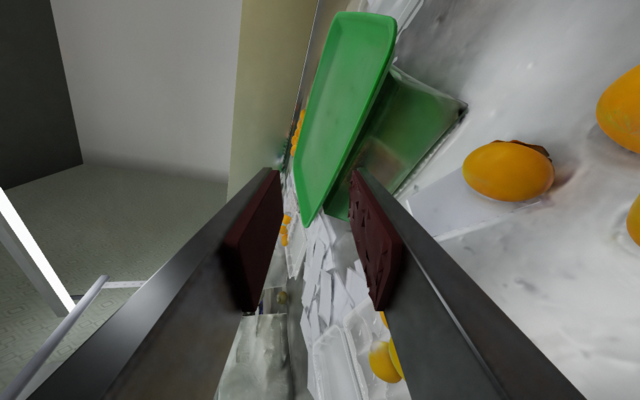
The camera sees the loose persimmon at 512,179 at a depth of 13.7 cm.
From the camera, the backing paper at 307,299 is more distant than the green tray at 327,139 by 23.8 cm.
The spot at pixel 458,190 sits 20.7 cm from the camera.
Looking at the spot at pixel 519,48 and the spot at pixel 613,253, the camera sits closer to the spot at pixel 613,253.
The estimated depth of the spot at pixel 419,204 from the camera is 25.1 cm.
